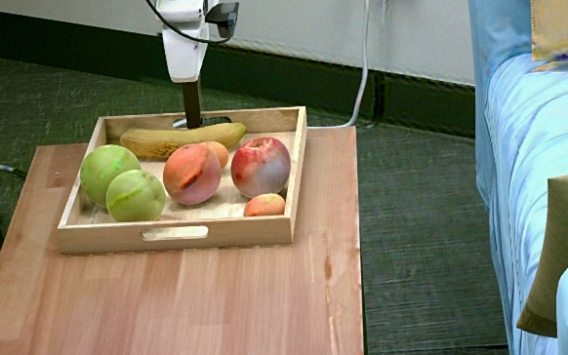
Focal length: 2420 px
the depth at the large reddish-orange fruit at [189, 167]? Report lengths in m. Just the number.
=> 3.1
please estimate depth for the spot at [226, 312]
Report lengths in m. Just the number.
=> 2.8
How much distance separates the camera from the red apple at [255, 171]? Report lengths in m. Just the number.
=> 3.1
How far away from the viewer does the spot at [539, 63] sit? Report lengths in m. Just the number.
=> 3.7
